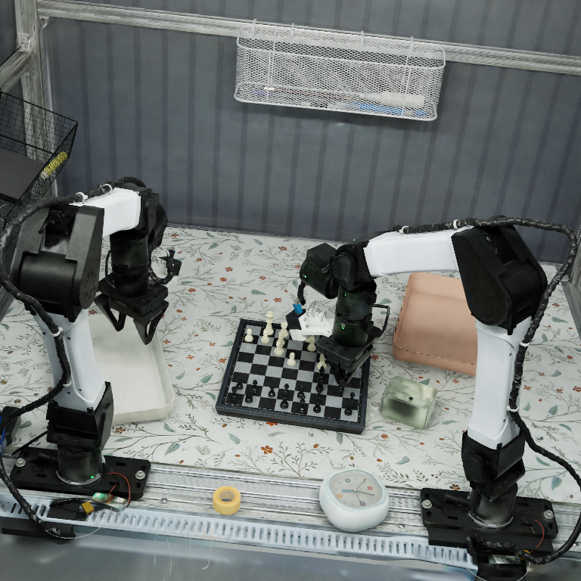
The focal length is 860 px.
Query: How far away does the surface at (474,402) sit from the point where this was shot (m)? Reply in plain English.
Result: The camera is 1.20 m from the surface at (474,402).
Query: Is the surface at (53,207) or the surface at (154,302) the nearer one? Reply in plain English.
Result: The surface at (53,207), I think.
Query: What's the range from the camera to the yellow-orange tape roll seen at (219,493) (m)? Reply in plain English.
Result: Its depth is about 1.27 m.
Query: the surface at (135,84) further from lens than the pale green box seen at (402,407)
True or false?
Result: true
